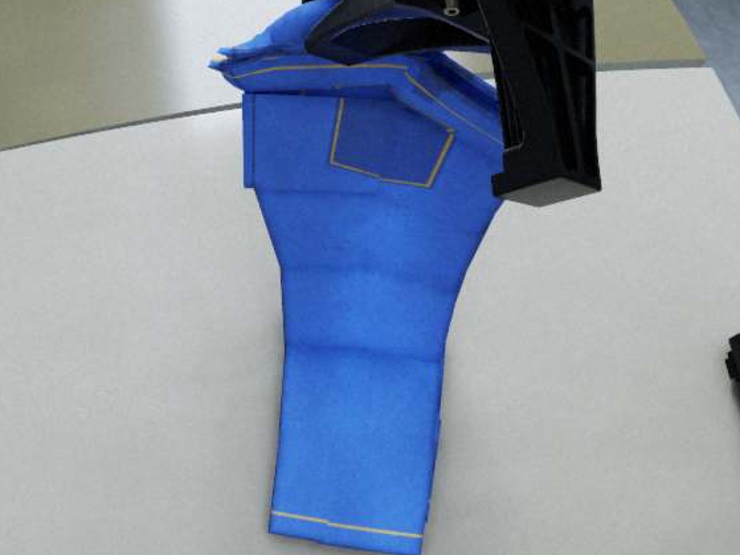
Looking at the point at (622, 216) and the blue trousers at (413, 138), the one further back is the point at (622, 216).
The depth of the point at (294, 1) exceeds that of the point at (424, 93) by 15.4 inches.
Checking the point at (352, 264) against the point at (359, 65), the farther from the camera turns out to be the point at (352, 264).
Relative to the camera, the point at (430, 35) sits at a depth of 7.7 inches.
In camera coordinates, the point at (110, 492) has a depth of 18.1 inches.
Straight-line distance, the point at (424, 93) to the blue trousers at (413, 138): 2.4 inches.
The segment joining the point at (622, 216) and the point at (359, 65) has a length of 16.4 inches.
